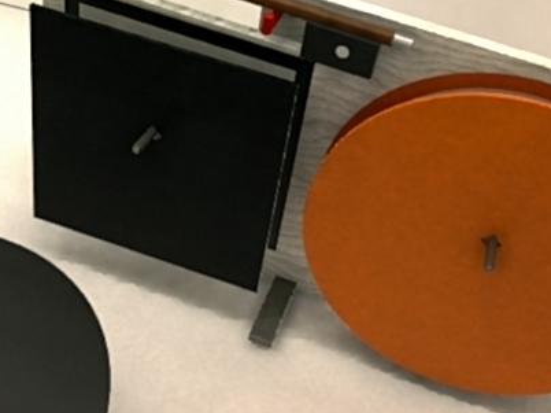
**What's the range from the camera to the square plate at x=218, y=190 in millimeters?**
422

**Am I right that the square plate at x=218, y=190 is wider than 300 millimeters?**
nope

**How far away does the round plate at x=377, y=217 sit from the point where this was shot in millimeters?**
408

